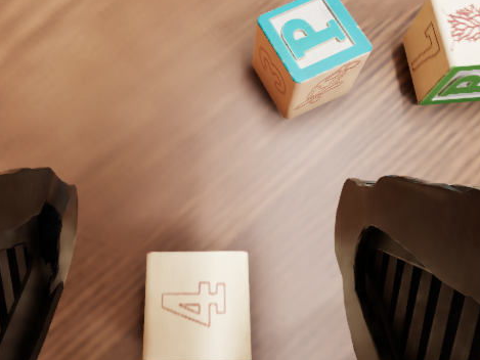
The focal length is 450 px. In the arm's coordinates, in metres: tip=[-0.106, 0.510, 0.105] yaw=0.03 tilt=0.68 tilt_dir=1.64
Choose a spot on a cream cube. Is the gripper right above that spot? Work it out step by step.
Cream cube: at (176, 330)
Going straight down, the gripper lands at: (213, 251)
Error right in the image ≈ -0.010 m
Error up in the image ≈ -0.022 m
Image right, in the arm's axes = (cos(yaw), sin(yaw)) = (cos(0.03), sin(0.03)) = (1.000, 0.030)
Image up, in the arm's axes = (-sin(yaw), cos(yaw)) = (-0.030, 1.000)
Move = error right × image right + error up × image up = -0.010 × (1.000, 0.030) + (-0.022) × (-0.030, 1.000) = (-0.009, -0.022) m
Goal = tip + move = (-0.106, 0.510) + (-0.009, -0.022) = (-0.115, 0.488) m
Length of the move = √((-0.009)² + (-0.022)²) = 0.024 m
Lined up (within 0.02 m)? 0.024 ≥ 0.02, so no
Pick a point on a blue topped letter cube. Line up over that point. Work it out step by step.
Blue topped letter cube: at (328, 54)
Going straight down, the gripper lands at: (213, 251)
Error right in the image ≈ 0.039 m
Error up in the image ≈ 0.066 m
Image right, in the arm's axes = (cos(yaw), sin(yaw)) = (cos(0.03), sin(0.03)) = (1.000, 0.030)
Image up, in the arm's axes = (-sin(yaw), cos(yaw)) = (-0.030, 1.000)
Move = error right × image right + error up × image up = 0.039 × (1.000, 0.030) + 0.066 × (-0.030, 1.000) = (0.037, 0.067) m
Goal = tip + move = (-0.106, 0.510) + (0.037, 0.067) = (-0.069, 0.577) m
Length of the move = √(0.037² + 0.067²) = 0.077 m
Lined up before moving (within 0.02 m)? 0.077 ≥ 0.02, so no
